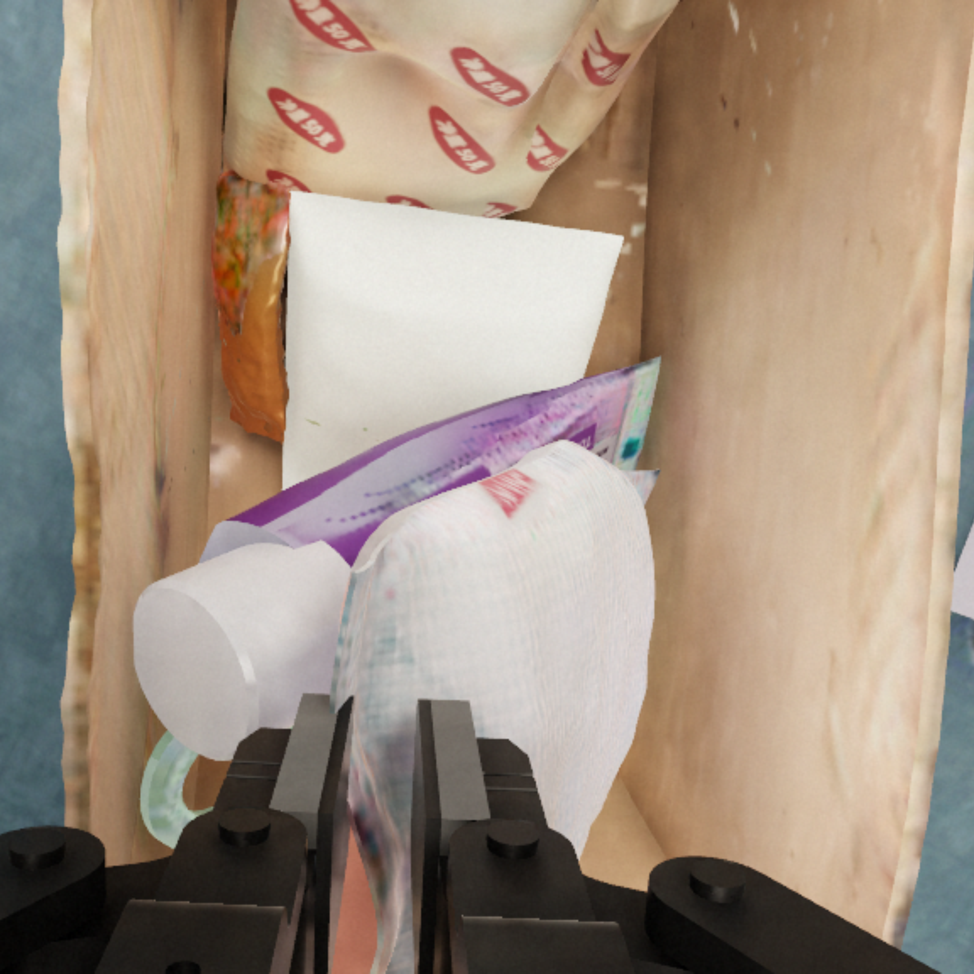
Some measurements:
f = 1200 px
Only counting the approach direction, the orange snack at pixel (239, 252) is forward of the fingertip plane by 16.0 cm.
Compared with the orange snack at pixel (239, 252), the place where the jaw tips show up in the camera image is lower.
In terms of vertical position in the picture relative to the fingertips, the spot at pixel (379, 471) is further up.
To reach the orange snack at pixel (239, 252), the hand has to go left.
